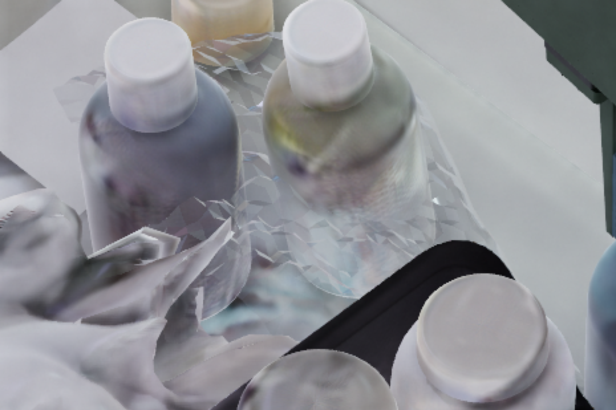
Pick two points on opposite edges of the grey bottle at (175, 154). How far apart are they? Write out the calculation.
Physical size ≈ 5.8 cm
Opposite edges: (79, 169), (241, 144)
Size in pixels = √((241 − 79)² + (169 − 144)²) = 164 px
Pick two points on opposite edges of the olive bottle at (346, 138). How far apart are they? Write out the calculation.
Physical size ≈ 5.5 cm
Opposite edges: (267, 151), (420, 126)
Size in pixels = √((420 − 267)² + (151 − 126)²) = 155 px
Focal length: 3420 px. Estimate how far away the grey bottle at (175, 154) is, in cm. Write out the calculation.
Distance from the camera = focal length × physical size ÷ size in pixels = 3420 × 5.8 ÷ 164 = 121.0 cm
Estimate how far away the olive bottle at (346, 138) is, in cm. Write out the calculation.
Distance from the camera = focal length × physical size ÷ size in pixels = 3420 × 5.5 ÷ 155 = 121.4 cm
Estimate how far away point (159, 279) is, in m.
1.17
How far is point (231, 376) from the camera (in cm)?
115.0
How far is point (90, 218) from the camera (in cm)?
123.1
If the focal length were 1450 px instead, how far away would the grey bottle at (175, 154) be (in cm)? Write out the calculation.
Distance from the camera = focal length × physical size ÷ size in pixels = 1450 × 5.8 ÷ 164 = 51.3 cm
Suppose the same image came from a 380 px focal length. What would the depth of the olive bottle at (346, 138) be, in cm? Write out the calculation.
Distance from the camera = focal length × physical size ÷ size in pixels = 380 × 5.5 ÷ 155 = 13.5 cm
